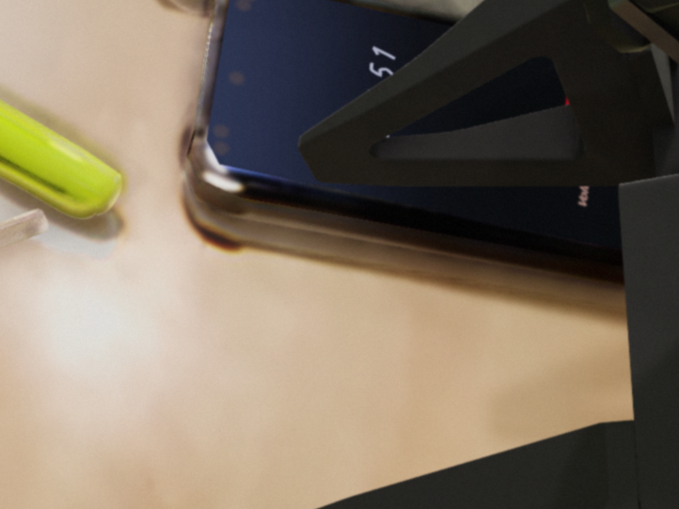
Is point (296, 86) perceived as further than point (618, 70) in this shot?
Yes

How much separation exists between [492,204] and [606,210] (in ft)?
0.115

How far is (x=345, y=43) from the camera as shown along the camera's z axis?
589 millimetres

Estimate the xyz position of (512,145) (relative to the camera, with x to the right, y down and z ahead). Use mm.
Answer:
(38, -24, 430)

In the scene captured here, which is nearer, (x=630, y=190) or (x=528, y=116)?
(x=630, y=190)

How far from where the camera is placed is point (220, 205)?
55.3cm

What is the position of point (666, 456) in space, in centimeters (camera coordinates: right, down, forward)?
(5.5, 3.4, 32.5)

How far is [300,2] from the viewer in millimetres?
595

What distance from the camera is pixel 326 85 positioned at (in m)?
0.578

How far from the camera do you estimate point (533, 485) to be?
1.097 feet

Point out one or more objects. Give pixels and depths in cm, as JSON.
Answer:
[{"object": "yellow highlighter", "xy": [38, 149], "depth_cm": 53.5}, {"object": "thin rod", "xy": [12, 230], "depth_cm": 52.9}]

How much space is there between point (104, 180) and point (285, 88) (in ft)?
0.226

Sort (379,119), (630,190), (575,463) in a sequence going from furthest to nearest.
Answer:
(379,119) > (630,190) > (575,463)

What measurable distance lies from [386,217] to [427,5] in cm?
8.7

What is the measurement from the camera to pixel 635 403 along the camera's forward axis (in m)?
0.331

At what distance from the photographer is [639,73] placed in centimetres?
40.5

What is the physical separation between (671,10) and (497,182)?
0.138 metres

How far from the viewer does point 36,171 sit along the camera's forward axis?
0.536 metres
